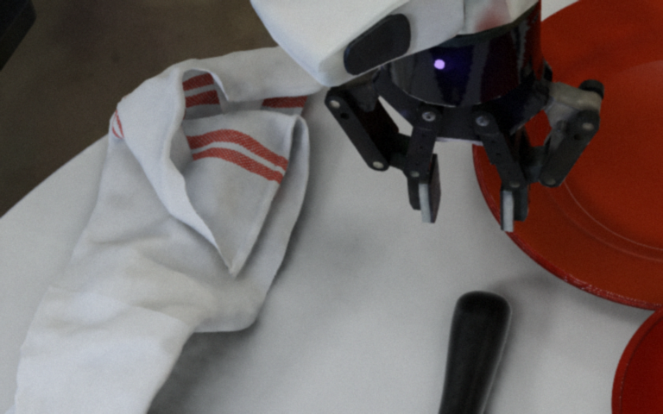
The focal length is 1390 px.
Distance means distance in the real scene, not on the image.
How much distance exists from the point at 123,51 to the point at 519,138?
141.7cm

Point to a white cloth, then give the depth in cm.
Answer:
(186, 191), 84.7 cm

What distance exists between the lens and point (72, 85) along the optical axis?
6.566 ft

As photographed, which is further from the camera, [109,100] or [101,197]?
[109,100]

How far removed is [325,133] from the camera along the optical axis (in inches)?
36.07

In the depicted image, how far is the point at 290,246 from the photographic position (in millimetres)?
864

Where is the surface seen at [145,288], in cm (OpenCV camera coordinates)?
(-10.4, 4.6, 77.5)

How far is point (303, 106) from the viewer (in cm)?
92.1

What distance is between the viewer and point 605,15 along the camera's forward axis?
90.9 centimetres

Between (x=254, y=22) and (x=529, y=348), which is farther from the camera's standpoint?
(x=254, y=22)

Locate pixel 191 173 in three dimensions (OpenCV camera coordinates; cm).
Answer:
(-8.6, -2.0, 85.6)

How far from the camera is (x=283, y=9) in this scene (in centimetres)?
56.6

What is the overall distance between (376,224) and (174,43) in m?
1.22

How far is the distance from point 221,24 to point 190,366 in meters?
1.27

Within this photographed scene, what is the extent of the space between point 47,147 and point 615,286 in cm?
128.7

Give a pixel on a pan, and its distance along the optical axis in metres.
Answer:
(476, 320), 0.784 metres

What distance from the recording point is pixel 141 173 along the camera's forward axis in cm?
90.1

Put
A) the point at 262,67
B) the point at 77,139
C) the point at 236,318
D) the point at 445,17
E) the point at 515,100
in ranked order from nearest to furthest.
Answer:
the point at 445,17
the point at 515,100
the point at 236,318
the point at 262,67
the point at 77,139

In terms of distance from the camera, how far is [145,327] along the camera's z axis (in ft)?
2.46
